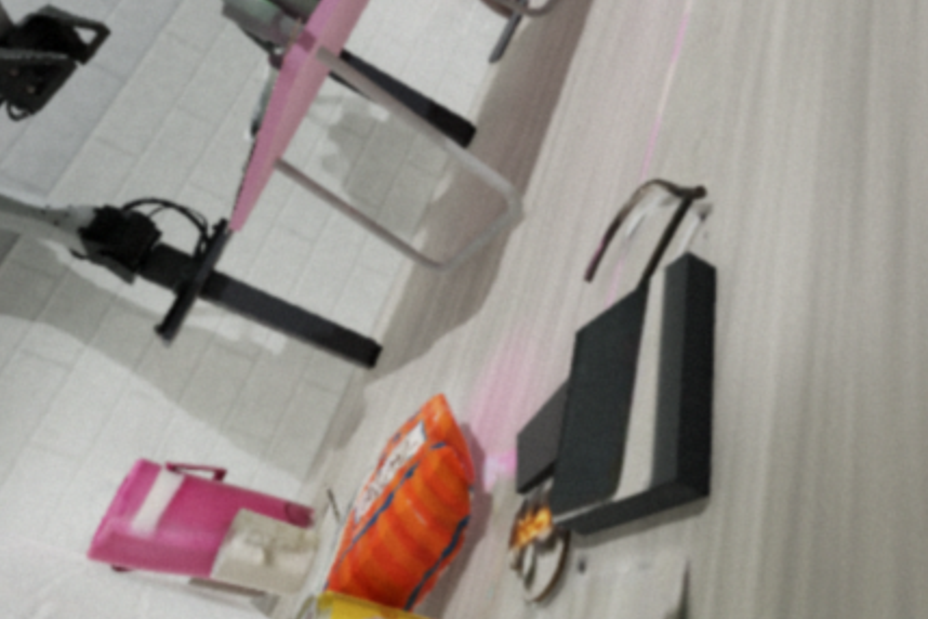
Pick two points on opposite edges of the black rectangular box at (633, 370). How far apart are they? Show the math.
Real size ≈ 13.6 cm
Edge pixels: (629, 521), (636, 288)
Size in pixels = √((636 - 629)² + (521 - 288)²) = 233 px
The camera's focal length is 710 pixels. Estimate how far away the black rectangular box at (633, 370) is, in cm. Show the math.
Depth = focal length · real size / size in pixels = 710 · 13.6 / 233 = 41.4 cm
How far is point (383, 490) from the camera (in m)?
0.543
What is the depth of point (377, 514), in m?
0.518
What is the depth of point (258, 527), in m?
0.901
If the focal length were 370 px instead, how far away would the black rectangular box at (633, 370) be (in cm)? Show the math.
Depth = focal length · real size / size in pixels = 370 · 13.6 / 233 = 21.6 cm
